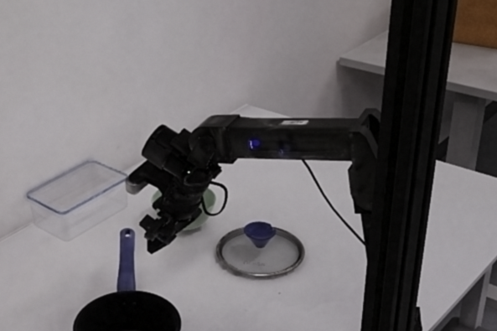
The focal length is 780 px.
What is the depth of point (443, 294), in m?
1.384
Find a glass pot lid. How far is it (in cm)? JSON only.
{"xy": [278, 252], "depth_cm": 149.3}
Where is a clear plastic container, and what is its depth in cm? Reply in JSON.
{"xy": [101, 189], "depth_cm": 163.1}
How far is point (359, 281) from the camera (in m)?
1.431
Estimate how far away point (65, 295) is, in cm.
145.4
